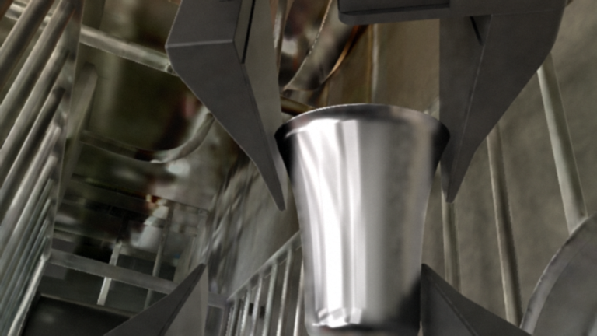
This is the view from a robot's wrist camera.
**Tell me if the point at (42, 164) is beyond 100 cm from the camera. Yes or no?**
No

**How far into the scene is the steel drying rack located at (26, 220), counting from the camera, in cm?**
Roughly 78.6 cm

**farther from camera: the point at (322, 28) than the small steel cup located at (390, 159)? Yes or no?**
Yes

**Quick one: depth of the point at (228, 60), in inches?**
Roughly 6.0 in

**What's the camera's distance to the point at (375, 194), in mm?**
Roughly 164 mm

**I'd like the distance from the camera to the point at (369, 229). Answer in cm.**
Roughly 16.2 cm

